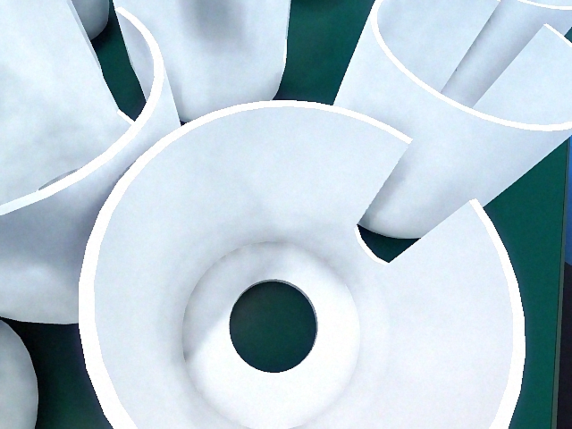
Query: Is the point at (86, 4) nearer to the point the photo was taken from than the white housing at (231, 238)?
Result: No
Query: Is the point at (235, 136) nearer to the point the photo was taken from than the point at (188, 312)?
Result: Yes
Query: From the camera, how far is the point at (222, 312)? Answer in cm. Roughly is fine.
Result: 12
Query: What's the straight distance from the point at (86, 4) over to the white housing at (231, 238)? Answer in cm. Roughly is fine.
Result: 16
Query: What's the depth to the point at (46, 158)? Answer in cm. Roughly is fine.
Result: 13
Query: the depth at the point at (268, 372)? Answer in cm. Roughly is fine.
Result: 11
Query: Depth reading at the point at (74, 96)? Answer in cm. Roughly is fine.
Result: 11
